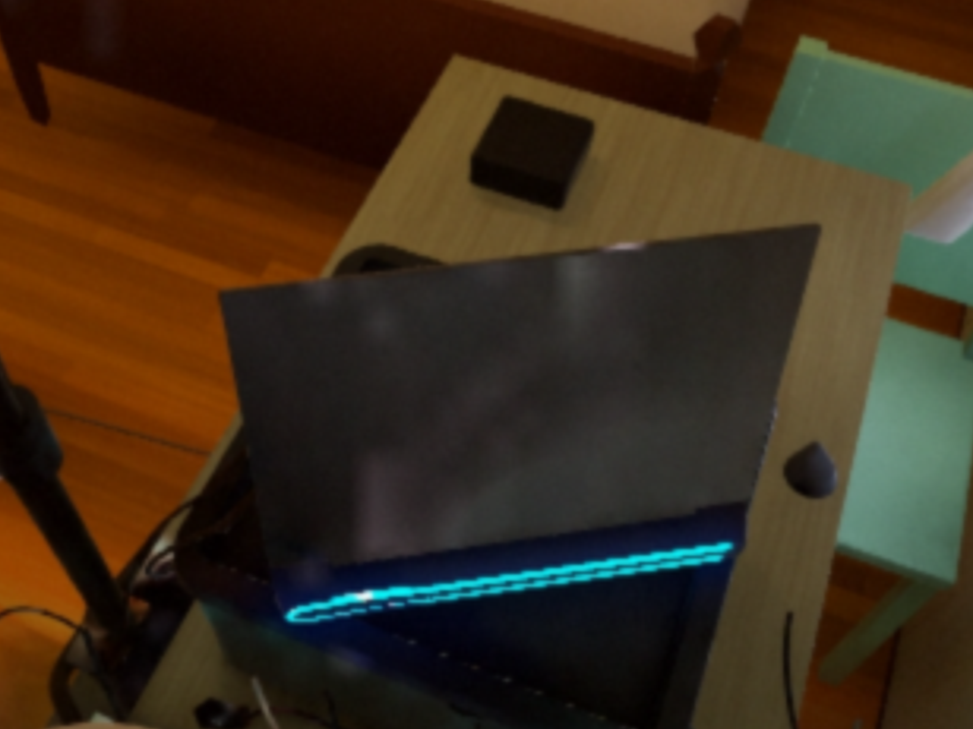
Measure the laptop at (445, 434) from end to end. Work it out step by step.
True span ≈ 34.8 cm
Edge pixels: (250, 457), (776, 397)
Apparent span = √((776 - 250)² + (457 - 397)²) = 529 px
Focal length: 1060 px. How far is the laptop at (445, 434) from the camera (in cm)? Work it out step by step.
Distance from the camera = focal length · true span / apparent span = 1060 · 34.8 / 529 = 69.7 cm
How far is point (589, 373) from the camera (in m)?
0.67
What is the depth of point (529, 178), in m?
1.22
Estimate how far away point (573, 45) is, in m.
1.76
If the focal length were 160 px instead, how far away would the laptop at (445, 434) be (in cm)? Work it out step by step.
Distance from the camera = focal length · true span / apparent span = 160 · 34.8 / 529 = 10.5 cm
